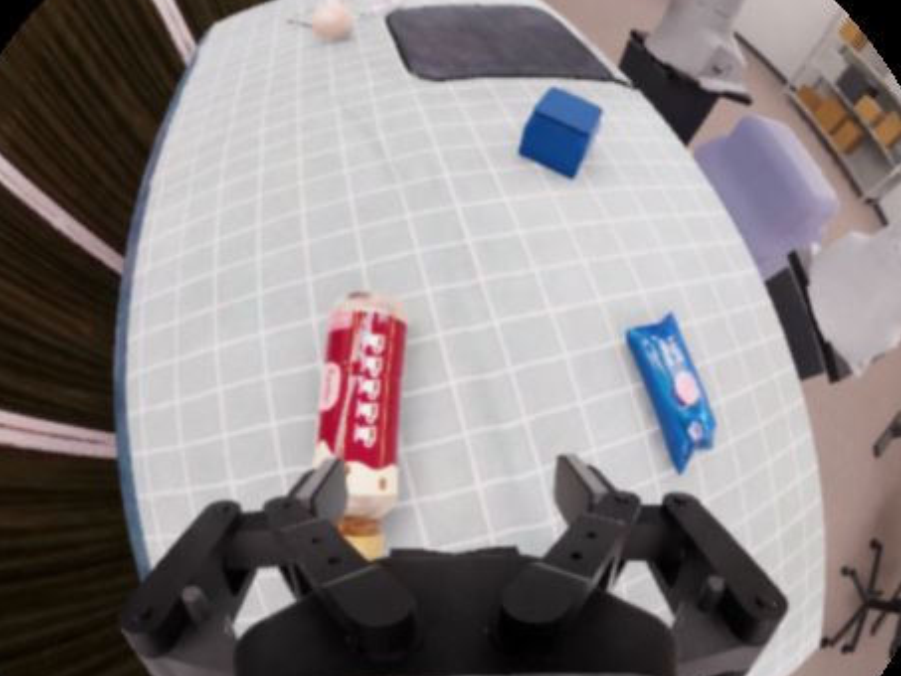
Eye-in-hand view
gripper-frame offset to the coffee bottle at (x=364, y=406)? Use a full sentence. It's 4.9 cm to the left, 1.1 cm up and 6.6 cm forward.
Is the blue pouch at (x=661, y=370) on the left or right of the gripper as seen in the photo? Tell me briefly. Right, I think.
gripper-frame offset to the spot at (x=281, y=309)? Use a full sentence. You'd move 13.7 cm to the left, 7.1 cm up and 14.7 cm forward.
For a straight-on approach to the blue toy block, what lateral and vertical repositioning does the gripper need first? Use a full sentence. The offset is 10.5 cm to the right and 22.9 cm up.
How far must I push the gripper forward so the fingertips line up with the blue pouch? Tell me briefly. 10.0 cm more.
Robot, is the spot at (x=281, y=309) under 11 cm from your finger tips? no
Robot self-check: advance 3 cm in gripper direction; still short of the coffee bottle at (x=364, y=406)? yes
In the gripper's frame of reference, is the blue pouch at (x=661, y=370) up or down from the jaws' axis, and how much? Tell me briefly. The gripper should go 2.7 cm up.
